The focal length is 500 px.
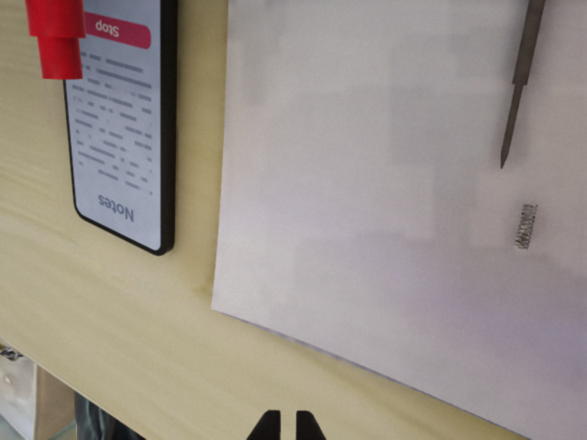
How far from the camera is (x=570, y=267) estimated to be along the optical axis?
6.55 inches

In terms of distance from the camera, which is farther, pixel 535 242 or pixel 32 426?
pixel 32 426

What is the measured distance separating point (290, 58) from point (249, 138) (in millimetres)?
40

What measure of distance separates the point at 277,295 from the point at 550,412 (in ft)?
0.396

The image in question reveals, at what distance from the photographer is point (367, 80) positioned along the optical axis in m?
0.181

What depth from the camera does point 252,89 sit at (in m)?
0.208

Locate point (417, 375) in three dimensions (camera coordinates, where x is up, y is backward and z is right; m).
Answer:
(-0.066, -0.213, 0.053)

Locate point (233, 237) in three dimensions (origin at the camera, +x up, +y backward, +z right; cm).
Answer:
(-0.9, -24.0, -2.9)

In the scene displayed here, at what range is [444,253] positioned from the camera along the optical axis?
0.188 m

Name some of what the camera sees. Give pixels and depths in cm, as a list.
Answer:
- thin dark ink refill (534, 13): 14.4 cm
- red pen (61, 61): 10.0 cm

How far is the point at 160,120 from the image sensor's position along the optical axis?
23.4cm

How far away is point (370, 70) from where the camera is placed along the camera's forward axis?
0.590 ft

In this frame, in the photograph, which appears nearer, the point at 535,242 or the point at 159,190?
the point at 535,242

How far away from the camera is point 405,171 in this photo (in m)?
0.186

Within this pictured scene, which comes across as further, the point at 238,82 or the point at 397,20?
the point at 238,82

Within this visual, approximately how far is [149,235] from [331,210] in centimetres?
11.0

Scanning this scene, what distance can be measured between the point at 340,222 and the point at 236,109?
0.217 feet

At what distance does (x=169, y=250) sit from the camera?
0.883 ft
